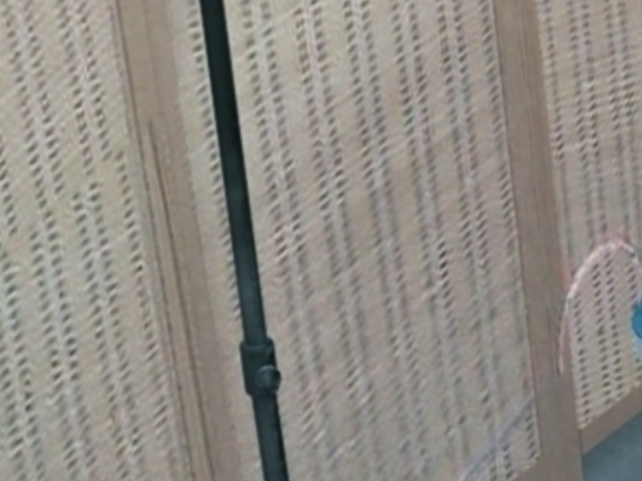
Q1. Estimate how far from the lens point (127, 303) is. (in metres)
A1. Maybe 3.31 m.

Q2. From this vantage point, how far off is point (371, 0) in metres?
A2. Maybe 3.48 m.

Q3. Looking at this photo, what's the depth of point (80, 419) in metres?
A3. Depth: 3.29 m.

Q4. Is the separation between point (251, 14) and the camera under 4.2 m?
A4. Yes

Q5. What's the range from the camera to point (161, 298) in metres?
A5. Approximately 3.35 m.

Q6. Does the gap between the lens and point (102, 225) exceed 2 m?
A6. Yes

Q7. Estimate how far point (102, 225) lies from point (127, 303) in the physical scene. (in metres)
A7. Somewhere around 0.09 m.

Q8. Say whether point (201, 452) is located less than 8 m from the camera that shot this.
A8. Yes

